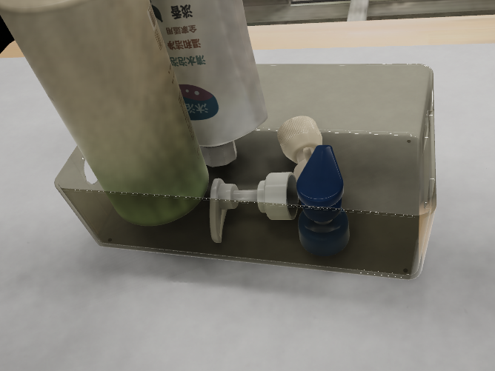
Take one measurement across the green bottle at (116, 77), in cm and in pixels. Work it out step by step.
True size: about 7.4 cm
Opposite edges: (51, 100), (169, 59)
Apparent size = sqrt((169 - 51)^2 + (100 - 59)^2) = 125 px
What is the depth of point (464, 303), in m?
0.315
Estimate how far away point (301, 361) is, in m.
0.305
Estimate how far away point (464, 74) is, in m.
0.472
